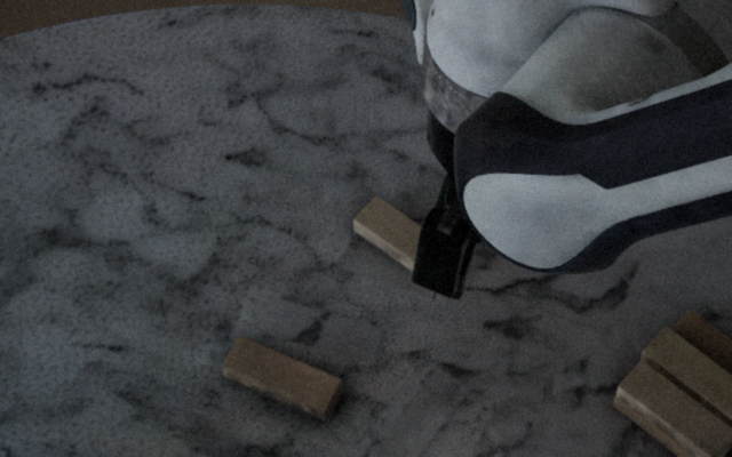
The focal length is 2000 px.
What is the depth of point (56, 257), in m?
1.347
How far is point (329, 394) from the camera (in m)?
1.274
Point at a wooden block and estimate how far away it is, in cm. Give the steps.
Pixel: (389, 227)
Opposite edges: (380, 248), (404, 215)
Size in the image = √((404 - 380)² + (248 - 215)²) = 41 px
Real size ≈ 2.8 cm
Depth = focal length × real size / size in the image = 2000 × 2.8 / 41 = 136.6 cm
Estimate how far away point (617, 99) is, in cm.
94.7
